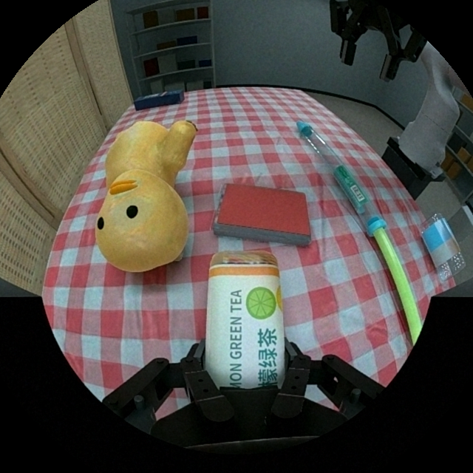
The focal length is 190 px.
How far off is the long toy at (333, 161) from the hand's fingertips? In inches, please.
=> approximately 12.1 inches
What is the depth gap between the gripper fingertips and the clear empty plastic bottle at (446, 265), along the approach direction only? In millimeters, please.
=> approximately 16 millimeters
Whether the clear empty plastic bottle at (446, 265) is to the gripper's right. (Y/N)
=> Y
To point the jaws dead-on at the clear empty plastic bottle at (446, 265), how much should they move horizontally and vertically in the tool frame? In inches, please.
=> right 12.9 inches, up 2.1 inches
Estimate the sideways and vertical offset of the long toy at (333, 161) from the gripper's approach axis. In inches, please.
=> right 6.3 inches, up 9.4 inches
